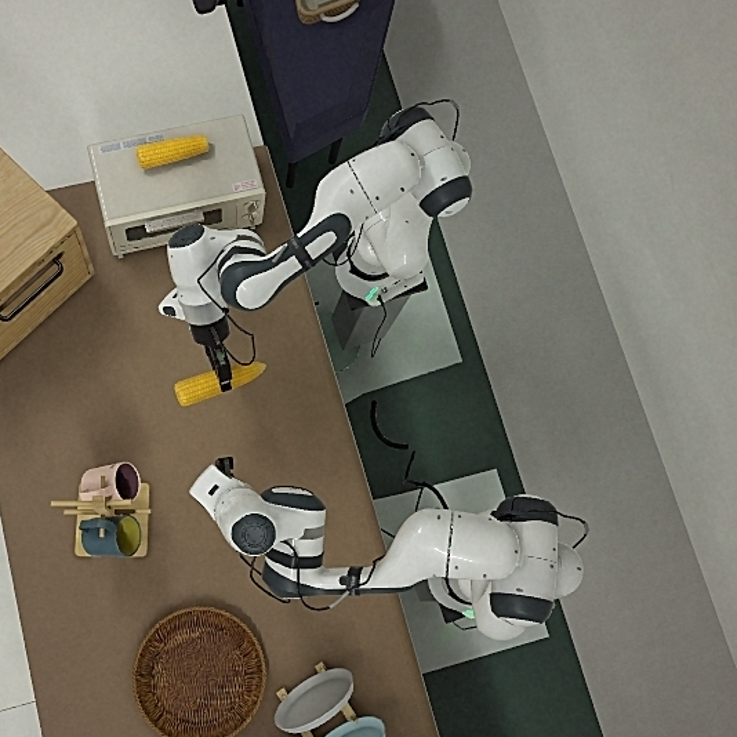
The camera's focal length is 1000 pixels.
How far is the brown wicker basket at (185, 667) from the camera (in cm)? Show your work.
True size ≈ 27.8 cm
Edge pixels: (132, 676), (266, 676)
Apparent size = 266 − 132 = 134 px
Distance from the camera = focal length × true size / apparent size = 1000 × 27.8 / 134 = 207.5 cm
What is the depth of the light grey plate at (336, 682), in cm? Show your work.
True size ≈ 18.1 cm
Edge pixels: (277, 726), (353, 676)
Apparent size = √((353 − 277)² + (726 − 676)²) = 91 px
Distance from the camera = focal length × true size / apparent size = 1000 × 18.1 / 91 = 198.9 cm
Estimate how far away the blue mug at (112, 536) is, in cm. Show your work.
True size ≈ 11.7 cm
Edge pixels: (81, 536), (140, 536)
Apparent size = 140 − 81 = 59 px
Distance from the camera = focal length × true size / apparent size = 1000 × 11.7 / 59 = 198.3 cm
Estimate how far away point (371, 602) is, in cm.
219.8
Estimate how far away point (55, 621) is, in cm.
213.5
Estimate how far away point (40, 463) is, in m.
2.222
